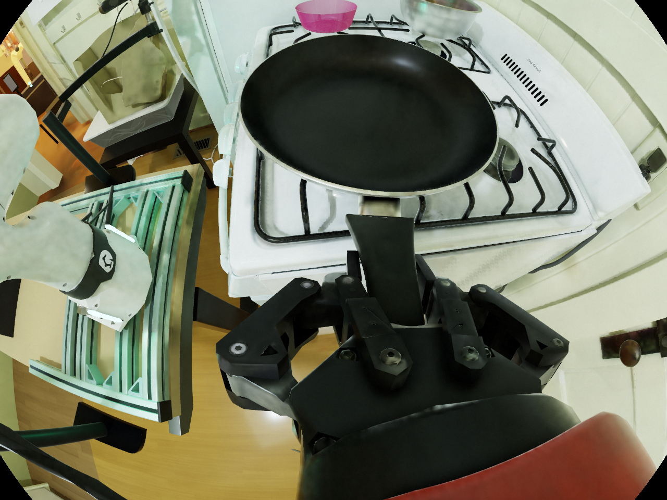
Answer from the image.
Prompt: Please tell me the depth of the black frying pan at column 358, row 100 as seen from the camera.
1) 531 millimetres 2) 278 millimetres 3) 145 millimetres 4) 1015 millimetres
Response: 2

Prompt: Determine whether the stove grate at column 419, row 225 is positioned farther from the camera than the plastic bin at column 111, row 134.
1) Yes 2) No
Response: 2

Prompt: Is it more than 300 millimetres from the camera to pixel column 194, row 22?
1) Yes 2) No
Response: 1

Prompt: i need the depth for the pink bowl at column 311, row 11
1) 406 millimetres 2) 244 millimetres
Response: 1

Prompt: Estimate depth: pixel column 48, row 242.
1) 105 millimetres 2) 193 millimetres
Response: 2

Prompt: How far does pixel column 125, row 265 lie from the point of view of this shot?
1) 717 millimetres 2) 81 millimetres 3) 347 millimetres 4) 168 millimetres
Response: 3

Prompt: How far into the scene is pixel column 553, row 114, counting from the camera?
1) 182 millimetres 2) 314 millimetres
Response: 2

Prompt: How far is pixel column 468, row 149 from where the picture was taken?
1) 242 millimetres 2) 134 millimetres
Response: 1

